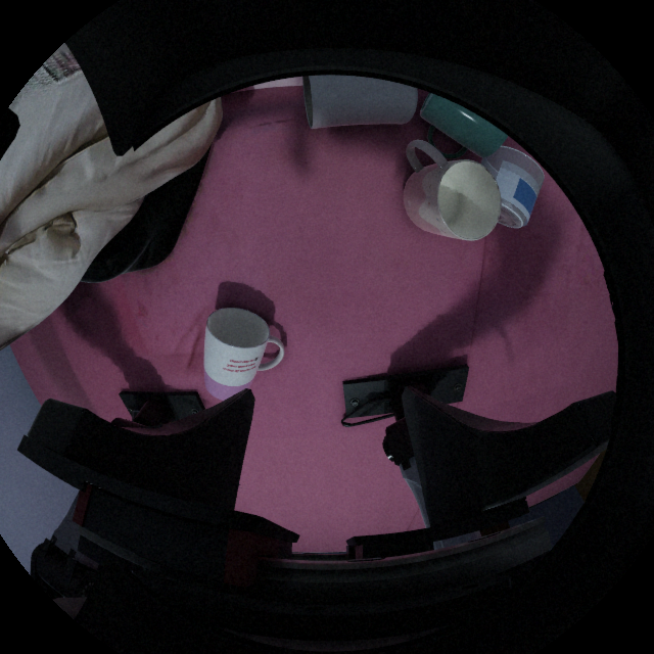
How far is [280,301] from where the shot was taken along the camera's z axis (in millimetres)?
348

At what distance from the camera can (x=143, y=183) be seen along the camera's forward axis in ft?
0.632

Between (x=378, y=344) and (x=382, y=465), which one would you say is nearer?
(x=378, y=344)

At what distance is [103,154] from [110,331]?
13.89 inches

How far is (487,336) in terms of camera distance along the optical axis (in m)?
0.400

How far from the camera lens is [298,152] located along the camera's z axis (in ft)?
0.892

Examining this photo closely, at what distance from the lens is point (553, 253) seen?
339mm

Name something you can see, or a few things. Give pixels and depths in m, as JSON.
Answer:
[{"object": "white mug", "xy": [463, 199], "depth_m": 0.283}]

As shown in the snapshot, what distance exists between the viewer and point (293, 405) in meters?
0.429

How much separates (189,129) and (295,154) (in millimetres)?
130

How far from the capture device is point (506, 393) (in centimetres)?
44.4

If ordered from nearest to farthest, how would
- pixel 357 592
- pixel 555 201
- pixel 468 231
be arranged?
pixel 357 592 → pixel 468 231 → pixel 555 201

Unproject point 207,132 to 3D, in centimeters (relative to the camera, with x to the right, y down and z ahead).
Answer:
(-12.4, -20.3, 20.7)

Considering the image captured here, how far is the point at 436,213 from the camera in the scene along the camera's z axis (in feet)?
0.731

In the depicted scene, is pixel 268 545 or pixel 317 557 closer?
pixel 268 545

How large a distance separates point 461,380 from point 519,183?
0.311 meters

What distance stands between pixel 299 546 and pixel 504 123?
1107mm

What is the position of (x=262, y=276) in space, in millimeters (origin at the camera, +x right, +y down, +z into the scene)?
(-84, -65, 334)
